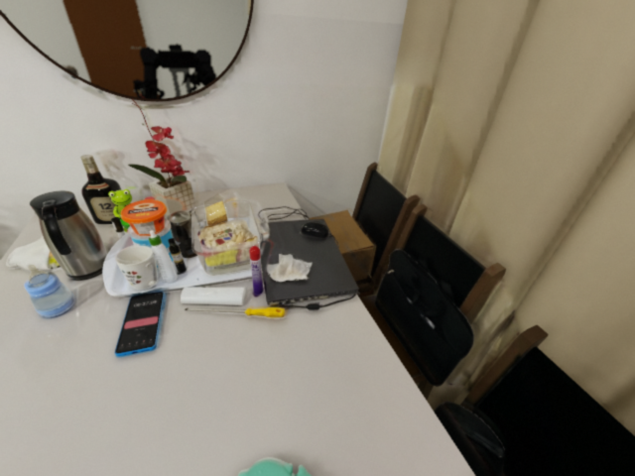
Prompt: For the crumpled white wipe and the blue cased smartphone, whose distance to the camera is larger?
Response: The crumpled white wipe.

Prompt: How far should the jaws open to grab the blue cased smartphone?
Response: 0.089 meters.

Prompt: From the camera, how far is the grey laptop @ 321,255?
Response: 0.900 meters.

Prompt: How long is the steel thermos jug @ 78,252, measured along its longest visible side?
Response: 0.203 meters.

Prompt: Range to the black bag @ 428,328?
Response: 0.915 meters.

